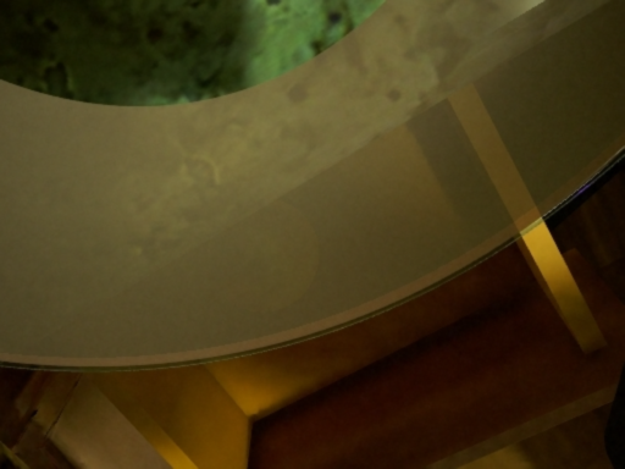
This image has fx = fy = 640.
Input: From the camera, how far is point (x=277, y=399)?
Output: It's about 480 mm away.
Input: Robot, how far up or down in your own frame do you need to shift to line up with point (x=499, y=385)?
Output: About 214 mm down.
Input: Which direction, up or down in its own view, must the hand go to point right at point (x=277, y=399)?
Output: Head down to aim at point (x=277, y=399).
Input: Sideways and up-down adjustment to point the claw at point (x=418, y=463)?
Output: It needs 68 mm to the right and 244 mm down.
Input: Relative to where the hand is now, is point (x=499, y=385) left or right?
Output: The answer is right.
